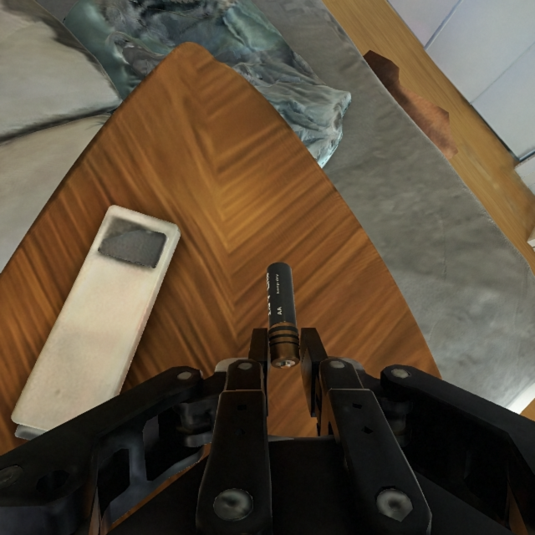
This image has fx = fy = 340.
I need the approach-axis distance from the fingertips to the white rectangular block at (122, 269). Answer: approximately 5.3 centimetres
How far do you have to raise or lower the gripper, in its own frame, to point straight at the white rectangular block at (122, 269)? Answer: up by 2.8 centimetres
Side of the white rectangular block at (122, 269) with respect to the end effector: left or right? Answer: left
